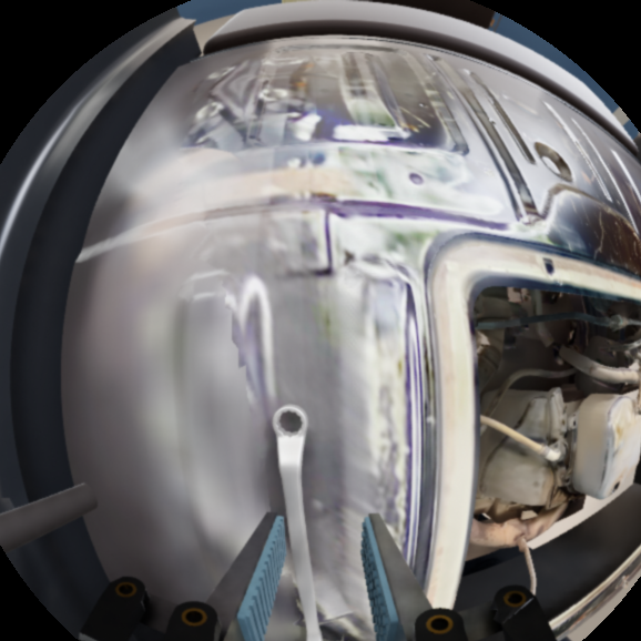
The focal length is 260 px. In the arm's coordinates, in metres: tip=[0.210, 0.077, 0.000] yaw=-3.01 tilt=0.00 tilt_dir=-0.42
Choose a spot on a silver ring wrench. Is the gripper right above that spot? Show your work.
Silver ring wrench: pixel (286, 455)
Spot straight below the gripper: (324, 498)
Error right in the image: about -0.019 m
Error up in the image: about 0.031 m
Image right, in the arm's axes = (cos(yaw), sin(yaw)) = (cos(-3.01), sin(-3.01)) = (-0.991, -0.131)
Image up, in the arm's axes = (-sin(yaw), cos(yaw)) = (0.131, -0.991)
Move = error right * image right + error up * image up = -0.019 * (-0.991, -0.131) + 0.031 * (0.131, -0.991) = (0.023, -0.028) m
Target = tip + move = (0.210, 0.077) + (0.023, -0.028) = (0.233, 0.049) m
Distance to move = sqrt(0.023^2 + (-0.028)^2) = 0.036 m
Lined up (within 0.02 m)? 0.036 >= 0.02, so no
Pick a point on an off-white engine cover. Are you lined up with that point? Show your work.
Off-white engine cover: pixel (592, 476)
Spot straight below the gripper: (324, 498)
Error right in the image: about 0.390 m
Error up in the image: about -0.086 m, after correcting for the viewing angle (in raw pixels, the point is above the landing spot)
Image right, in the arm's axes = (cos(yaw), sin(yaw)) = (cos(-3.01), sin(-3.01)) = (-0.991, -0.131)
Image up, in the arm's axes = (-sin(yaw), cos(yaw)) = (0.131, -0.991)
Move = error right * image right + error up * image up = 0.390 * (-0.991, -0.131) + (-0.086) * (0.131, -0.991) = (-0.398, 0.034) m
Target = tip + move = (0.210, 0.077) + (-0.398, 0.034) = (-0.188, 0.111) m
Distance to move = sqrt((-0.398)^2 + 0.034^2) = 0.399 m
Lined up (within 0.02 m)? 0.399 >= 0.02, so no
